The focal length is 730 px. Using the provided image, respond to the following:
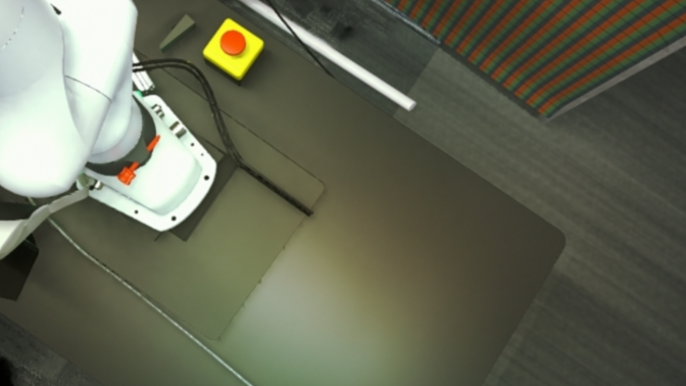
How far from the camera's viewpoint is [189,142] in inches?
44.42

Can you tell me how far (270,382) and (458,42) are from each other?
3.710ft

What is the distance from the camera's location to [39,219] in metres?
1.011

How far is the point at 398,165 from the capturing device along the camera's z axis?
1221 millimetres

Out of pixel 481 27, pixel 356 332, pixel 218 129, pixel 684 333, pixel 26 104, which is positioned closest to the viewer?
pixel 26 104

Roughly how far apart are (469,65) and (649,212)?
68.1 cm

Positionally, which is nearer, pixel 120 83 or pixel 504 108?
pixel 120 83

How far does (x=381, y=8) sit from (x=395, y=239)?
43.90 inches

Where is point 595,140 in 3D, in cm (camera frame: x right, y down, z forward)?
(74.3, -15.5, 216.0)

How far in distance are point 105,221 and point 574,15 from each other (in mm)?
1028

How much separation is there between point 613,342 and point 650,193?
17.70 inches

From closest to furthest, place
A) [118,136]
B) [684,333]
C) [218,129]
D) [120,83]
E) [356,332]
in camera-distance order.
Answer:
[120,83] → [118,136] → [218,129] → [356,332] → [684,333]

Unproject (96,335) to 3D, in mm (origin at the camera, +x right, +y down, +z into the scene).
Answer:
(-385, 223, 1135)

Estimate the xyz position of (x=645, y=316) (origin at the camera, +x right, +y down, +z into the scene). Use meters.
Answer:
(0.868, 0.353, 2.114)

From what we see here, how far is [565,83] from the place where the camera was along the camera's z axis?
1.800 metres

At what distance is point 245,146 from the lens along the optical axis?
46.56 inches

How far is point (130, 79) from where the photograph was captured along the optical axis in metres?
0.854

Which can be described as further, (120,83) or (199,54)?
(199,54)

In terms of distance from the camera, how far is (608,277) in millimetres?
2116

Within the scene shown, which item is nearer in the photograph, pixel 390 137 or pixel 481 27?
pixel 390 137

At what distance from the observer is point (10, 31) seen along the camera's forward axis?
1.951ft

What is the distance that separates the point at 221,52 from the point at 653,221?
152.0 cm

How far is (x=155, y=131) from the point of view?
1.025 meters
